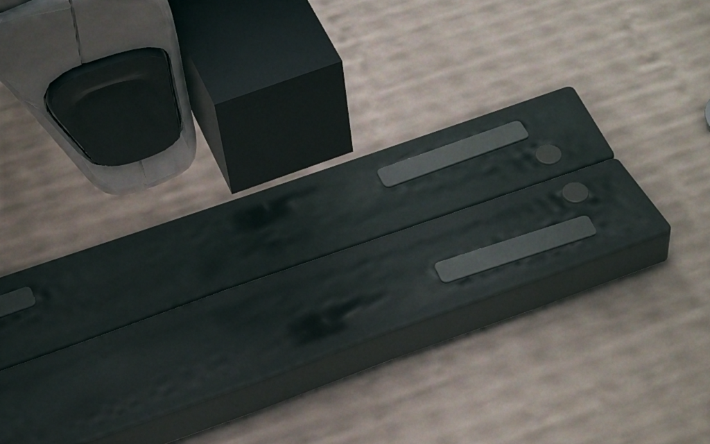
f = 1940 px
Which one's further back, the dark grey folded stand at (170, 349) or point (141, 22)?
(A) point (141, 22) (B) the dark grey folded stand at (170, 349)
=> B
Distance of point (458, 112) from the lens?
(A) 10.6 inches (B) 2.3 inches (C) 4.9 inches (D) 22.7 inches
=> D
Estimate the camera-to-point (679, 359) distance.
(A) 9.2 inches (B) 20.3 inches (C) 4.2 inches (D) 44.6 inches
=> B
